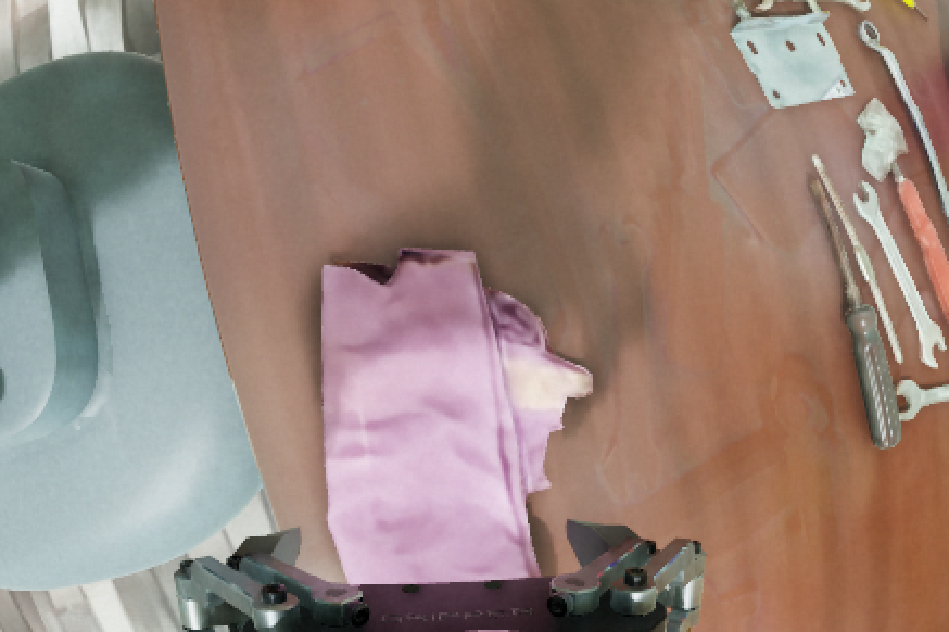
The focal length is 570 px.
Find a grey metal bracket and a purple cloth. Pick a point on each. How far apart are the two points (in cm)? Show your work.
Grey metal bracket: at (776, 64), depth ≈ 25.1 cm
Purple cloth: at (400, 394), depth ≈ 24.7 cm
Gap in the image plane ≈ 28.6 cm
Depth gap = 25.1 - 24.7 = 0.4 cm
Distance = √(gap in the image plane² + depth gap²) = √(28.6² + 0.4²) = 28.6 cm
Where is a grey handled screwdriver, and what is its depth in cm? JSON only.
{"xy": [887, 426], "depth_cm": 25.0}
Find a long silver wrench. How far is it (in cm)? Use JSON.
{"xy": [884, 53], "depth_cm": 24.4}
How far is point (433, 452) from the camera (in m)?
0.246
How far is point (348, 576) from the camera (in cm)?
24.7
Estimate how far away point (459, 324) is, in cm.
24.3
